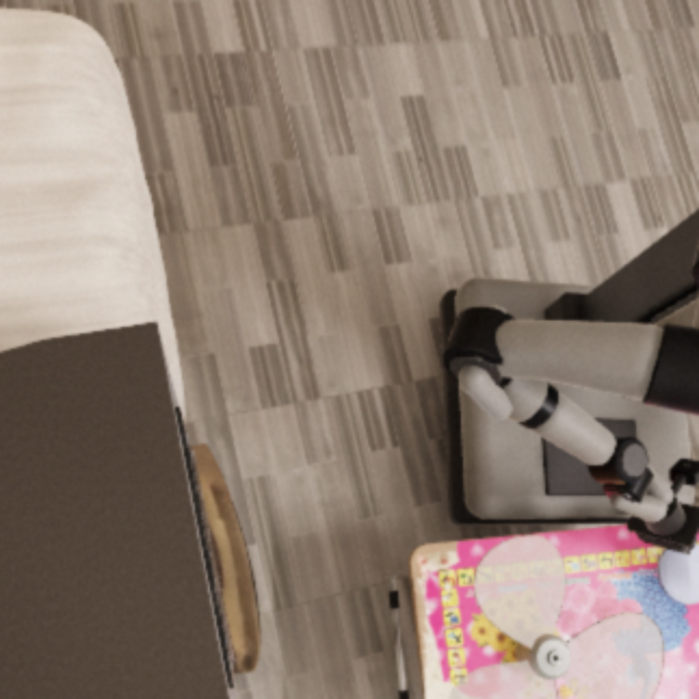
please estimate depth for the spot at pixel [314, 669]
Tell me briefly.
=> The depth of the spot at pixel [314, 669] is 1.22 metres.
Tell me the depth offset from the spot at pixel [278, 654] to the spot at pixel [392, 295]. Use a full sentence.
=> The spot at pixel [392, 295] is more remote from the camera than the spot at pixel [278, 654] by 0.29 metres.
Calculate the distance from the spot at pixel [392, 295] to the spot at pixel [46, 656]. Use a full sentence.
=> As the crow flies, the spot at pixel [392, 295] to the spot at pixel [46, 656] is 1.10 metres.
